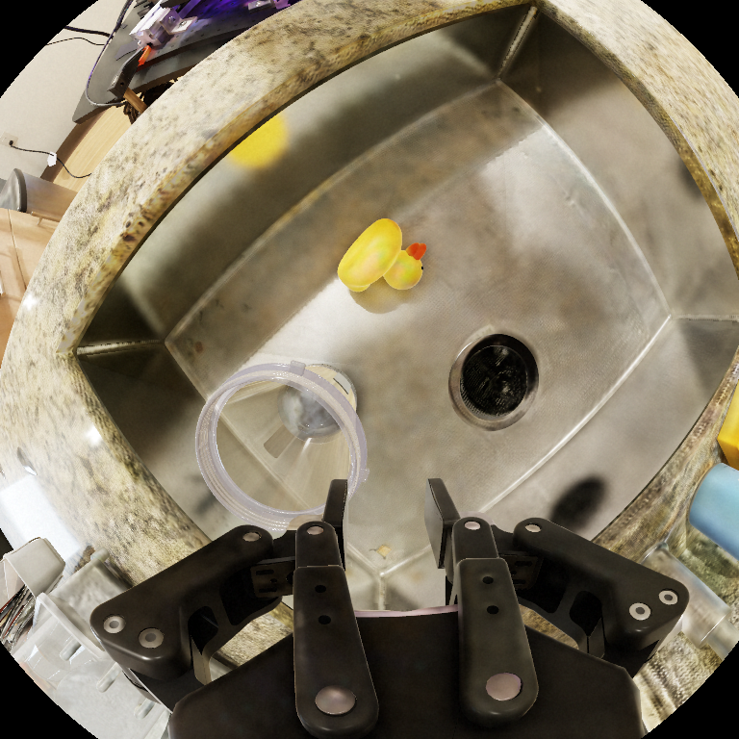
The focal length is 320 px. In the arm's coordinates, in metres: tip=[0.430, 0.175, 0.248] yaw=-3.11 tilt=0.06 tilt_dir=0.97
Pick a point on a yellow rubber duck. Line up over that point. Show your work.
Yellow rubber duck: at (358, 260)
Spot straight below the gripper: (383, 399)
Error right in the picture ~ -0.020 m
Error up in the picture ~ 0.128 m
Picture right, in the arm's axes = (cos(yaw), sin(yaw)) = (cos(-3.11), sin(-3.11)) = (-1.000, -0.032)
Picture up, in the arm's axes = (-sin(yaw), cos(yaw)) = (0.032, -1.000)
Move = error right * picture right + error up * picture up = -0.020 * (-1.000, -0.032) + 0.128 * (0.032, -1.000) = (0.024, -0.127) m
New position = tip + move = (0.430, 0.175) + (0.024, -0.127) = (0.454, 0.048) m
Distance to move = sqrt(0.024**2 + (-0.127)**2) = 0.129 m
Lined up to begin with (within 0.02 m)? 0.129 >= 0.02, so no
